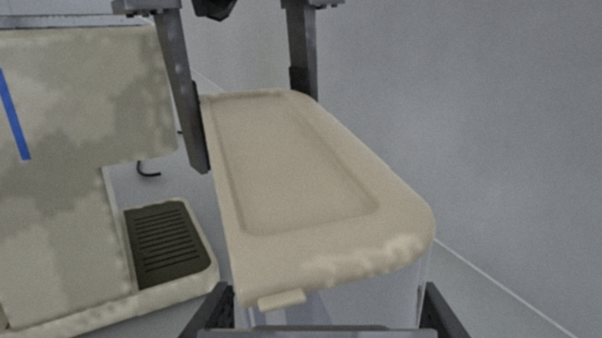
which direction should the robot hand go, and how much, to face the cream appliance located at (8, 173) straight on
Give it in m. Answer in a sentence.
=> Jog 0.252m to the left and 0.024m up.
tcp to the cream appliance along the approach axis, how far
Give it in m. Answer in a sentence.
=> I'd say 0.165m.
